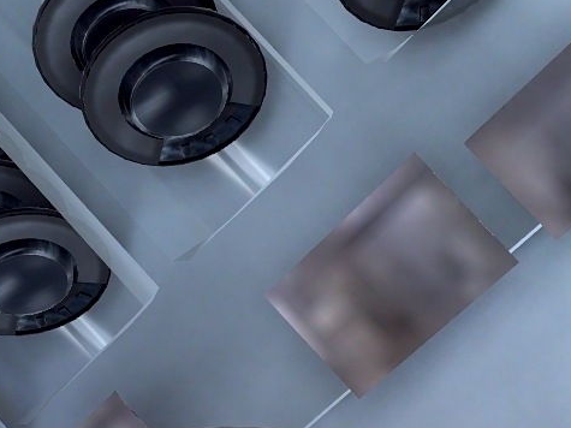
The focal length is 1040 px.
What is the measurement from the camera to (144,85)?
0.558 feet

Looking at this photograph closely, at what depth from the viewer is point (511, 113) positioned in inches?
5.96

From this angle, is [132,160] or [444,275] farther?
[132,160]

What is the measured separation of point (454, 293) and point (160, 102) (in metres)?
0.058

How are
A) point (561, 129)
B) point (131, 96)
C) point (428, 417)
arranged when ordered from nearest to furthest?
point (561, 129) → point (131, 96) → point (428, 417)

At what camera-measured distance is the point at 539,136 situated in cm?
15.1

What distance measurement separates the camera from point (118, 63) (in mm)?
168

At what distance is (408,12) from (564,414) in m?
0.076

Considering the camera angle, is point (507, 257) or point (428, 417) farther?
point (428, 417)

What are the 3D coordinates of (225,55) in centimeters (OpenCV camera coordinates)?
(-1.0, -2.6, 17.3)

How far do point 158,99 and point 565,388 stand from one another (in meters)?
0.087

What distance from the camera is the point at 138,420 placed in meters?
0.181

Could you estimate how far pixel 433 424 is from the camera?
0.193 meters

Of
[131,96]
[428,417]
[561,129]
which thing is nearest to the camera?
[561,129]

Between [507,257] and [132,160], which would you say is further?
[132,160]

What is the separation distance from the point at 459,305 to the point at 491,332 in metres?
0.030

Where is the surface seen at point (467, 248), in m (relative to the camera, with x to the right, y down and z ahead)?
(0.027, 0.005, 0.157)

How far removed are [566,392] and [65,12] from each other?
0.355ft

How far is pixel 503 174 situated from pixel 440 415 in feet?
0.190

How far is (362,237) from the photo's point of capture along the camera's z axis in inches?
6.38

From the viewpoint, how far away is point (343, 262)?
16.4cm

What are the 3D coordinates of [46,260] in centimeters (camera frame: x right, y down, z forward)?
(-4.3, 0.8, 18.7)

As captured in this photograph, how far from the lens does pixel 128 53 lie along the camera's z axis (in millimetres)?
167
